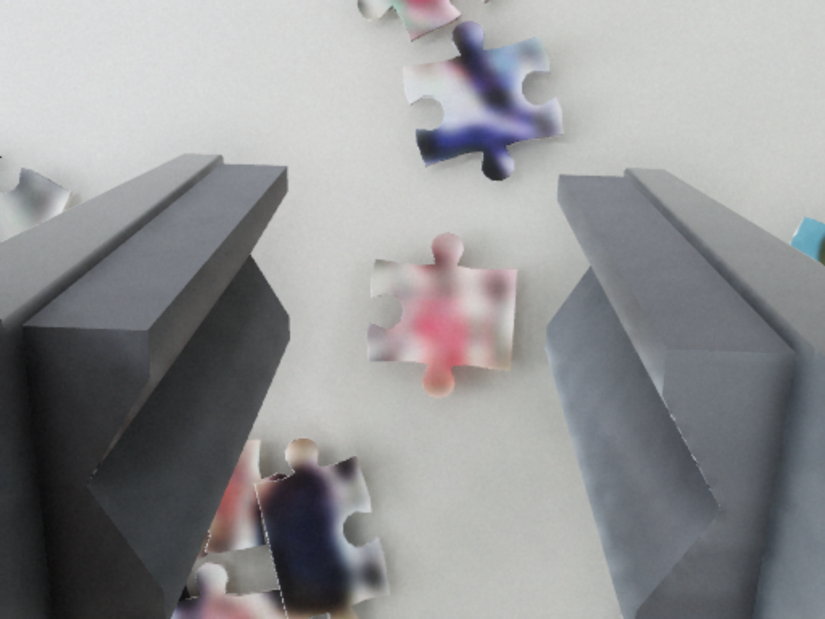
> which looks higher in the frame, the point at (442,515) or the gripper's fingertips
the gripper's fingertips
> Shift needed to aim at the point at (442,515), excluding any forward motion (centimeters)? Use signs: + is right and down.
[0.3, 4.1]
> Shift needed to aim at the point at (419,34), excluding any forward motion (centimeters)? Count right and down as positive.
[-0.1, -2.4]
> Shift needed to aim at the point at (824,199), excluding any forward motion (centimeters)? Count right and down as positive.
[5.7, -0.1]
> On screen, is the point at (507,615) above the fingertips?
no
